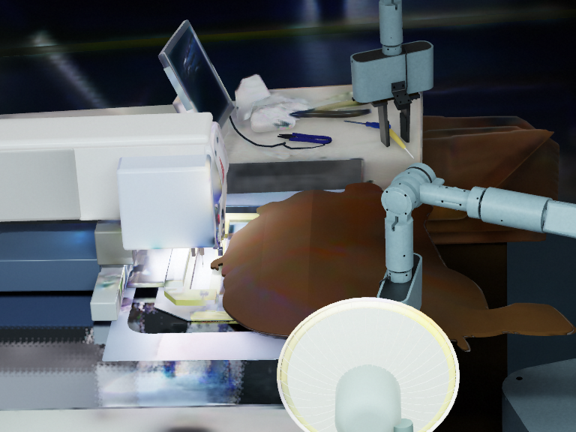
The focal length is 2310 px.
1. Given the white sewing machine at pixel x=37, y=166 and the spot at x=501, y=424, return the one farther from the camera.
The spot at x=501, y=424
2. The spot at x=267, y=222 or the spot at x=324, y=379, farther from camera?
The spot at x=267, y=222
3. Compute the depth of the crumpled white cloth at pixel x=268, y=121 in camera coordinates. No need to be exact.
4.4m
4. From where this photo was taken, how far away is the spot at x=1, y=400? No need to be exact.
3.6m
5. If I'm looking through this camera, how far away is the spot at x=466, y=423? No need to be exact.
4.5m
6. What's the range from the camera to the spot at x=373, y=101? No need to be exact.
4.3m
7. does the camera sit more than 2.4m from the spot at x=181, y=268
Yes
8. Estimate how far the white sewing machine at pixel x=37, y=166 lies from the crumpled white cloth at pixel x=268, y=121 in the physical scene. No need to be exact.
0.8m
